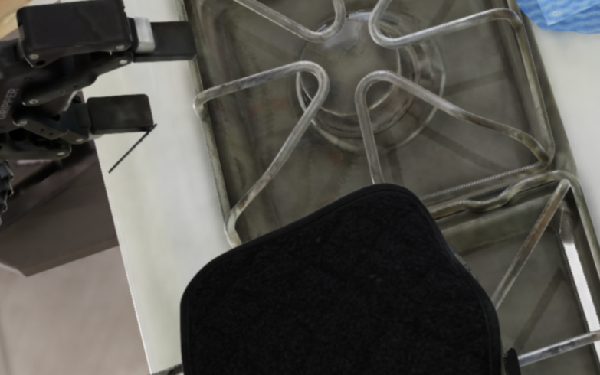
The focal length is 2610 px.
Camera distance of the burner grate near (374, 20)? (in m) -> 1.68 meters
Need depth of pixel (29, 83) from the camera. (in m) -> 1.44 meters
Pixel (139, 293) from the burner grate near (374, 20), distance? (in m) -> 0.23 meters
Measure pixel (29, 83) to pixel (452, 357), straight line. (in m) -> 0.28 meters
Distance from camera: which is greater, pixel (459, 171) or pixel (452, 357)? -> pixel (459, 171)
how far pixel (426, 58) from pixel (459, 171)
(in m) -> 0.08 meters
